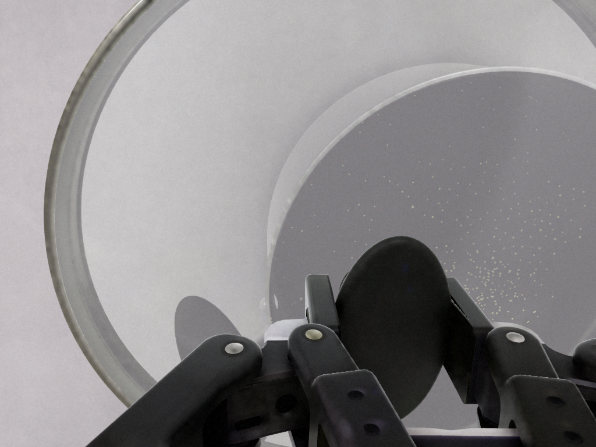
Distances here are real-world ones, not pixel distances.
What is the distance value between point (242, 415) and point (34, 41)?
1.000ft

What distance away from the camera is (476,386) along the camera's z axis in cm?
13.5

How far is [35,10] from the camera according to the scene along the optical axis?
322 mm

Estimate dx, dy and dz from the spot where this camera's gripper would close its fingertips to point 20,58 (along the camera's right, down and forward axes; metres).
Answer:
(-0.201, -0.130, 0.160)

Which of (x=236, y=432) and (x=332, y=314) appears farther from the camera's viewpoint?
(x=332, y=314)

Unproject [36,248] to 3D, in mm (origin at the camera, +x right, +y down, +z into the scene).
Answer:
(-185, 17, 370)

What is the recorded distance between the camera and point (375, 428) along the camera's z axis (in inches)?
3.36

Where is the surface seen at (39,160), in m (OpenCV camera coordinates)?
(-0.173, -0.042, 0.351)

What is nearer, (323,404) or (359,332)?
(323,404)

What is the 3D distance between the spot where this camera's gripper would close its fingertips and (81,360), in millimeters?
308

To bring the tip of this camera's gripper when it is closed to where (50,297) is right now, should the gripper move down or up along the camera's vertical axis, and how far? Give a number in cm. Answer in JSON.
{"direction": "down", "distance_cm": 2.8}

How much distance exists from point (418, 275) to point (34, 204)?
0.306 m

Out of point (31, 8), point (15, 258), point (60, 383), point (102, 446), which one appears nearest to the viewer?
point (102, 446)

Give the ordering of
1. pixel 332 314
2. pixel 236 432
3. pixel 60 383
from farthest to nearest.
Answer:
pixel 60 383 → pixel 332 314 → pixel 236 432

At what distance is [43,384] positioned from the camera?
404 millimetres

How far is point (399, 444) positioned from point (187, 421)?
0.125 ft

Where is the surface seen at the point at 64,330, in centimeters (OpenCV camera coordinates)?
(-17.4, 8.0, 39.0)

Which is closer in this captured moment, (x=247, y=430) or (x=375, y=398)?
(x=375, y=398)

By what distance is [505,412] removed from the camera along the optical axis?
4.06 inches

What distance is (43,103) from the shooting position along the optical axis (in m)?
0.339

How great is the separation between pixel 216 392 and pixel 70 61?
0.295 metres

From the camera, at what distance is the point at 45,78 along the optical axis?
1.098 feet

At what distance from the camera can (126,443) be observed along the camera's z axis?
0.087 meters

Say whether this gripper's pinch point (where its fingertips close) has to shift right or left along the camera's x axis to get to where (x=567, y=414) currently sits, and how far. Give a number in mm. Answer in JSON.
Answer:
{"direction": "right", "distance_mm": 20}

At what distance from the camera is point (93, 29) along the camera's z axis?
327mm
